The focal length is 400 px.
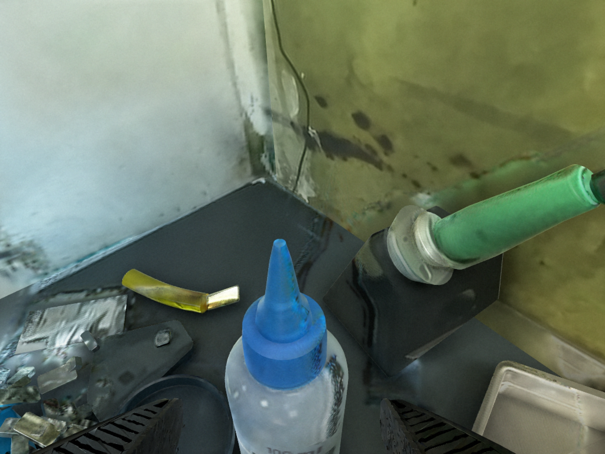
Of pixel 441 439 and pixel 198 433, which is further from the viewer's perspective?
pixel 198 433

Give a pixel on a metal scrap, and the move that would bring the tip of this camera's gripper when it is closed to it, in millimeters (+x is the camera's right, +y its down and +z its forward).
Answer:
(23,393), offset (-104, 13, 36)

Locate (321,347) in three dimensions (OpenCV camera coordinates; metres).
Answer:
(0.005, 0.031, 0.103)

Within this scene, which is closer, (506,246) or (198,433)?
(506,246)

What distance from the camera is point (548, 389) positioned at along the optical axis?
0.522 ft

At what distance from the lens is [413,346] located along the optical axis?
171mm

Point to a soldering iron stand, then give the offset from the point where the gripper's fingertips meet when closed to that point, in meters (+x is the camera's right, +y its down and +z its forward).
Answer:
[377,306], offset (0.038, -0.019, 0.047)

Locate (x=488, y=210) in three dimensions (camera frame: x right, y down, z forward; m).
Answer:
(0.059, -0.005, 0.127)

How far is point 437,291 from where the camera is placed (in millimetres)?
161

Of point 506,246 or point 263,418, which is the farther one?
point 506,246

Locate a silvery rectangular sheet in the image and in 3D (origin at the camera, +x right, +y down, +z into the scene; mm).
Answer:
(49,324), at (-127, 49, 199)

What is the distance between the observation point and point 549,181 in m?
0.110

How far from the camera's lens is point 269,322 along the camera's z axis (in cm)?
9.8

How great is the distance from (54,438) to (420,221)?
0.158m

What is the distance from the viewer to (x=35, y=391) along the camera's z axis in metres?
0.160

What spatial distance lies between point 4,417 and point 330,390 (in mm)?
139

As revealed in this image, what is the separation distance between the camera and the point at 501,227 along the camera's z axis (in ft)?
0.404

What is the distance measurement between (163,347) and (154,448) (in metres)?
0.097

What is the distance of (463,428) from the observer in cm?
9.5

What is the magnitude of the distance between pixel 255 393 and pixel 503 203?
9.2 cm
